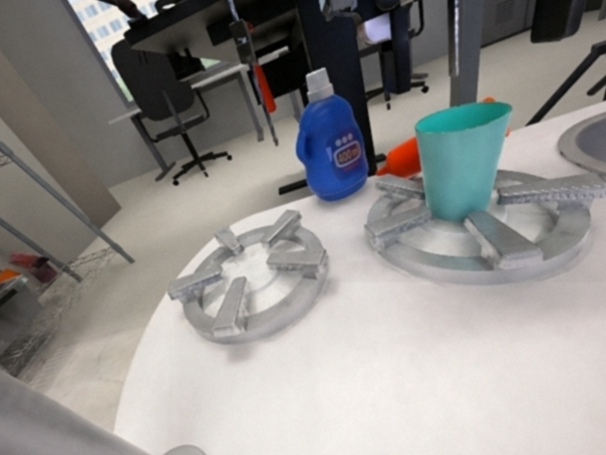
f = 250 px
- the blue detergent bottle seen at (x=325, y=125) z-depth: 9.8 inches
- the teal cup seen at (x=453, y=145) z-depth: 6.3 inches
- point (x=518, y=132) z-depth: 12.0 inches
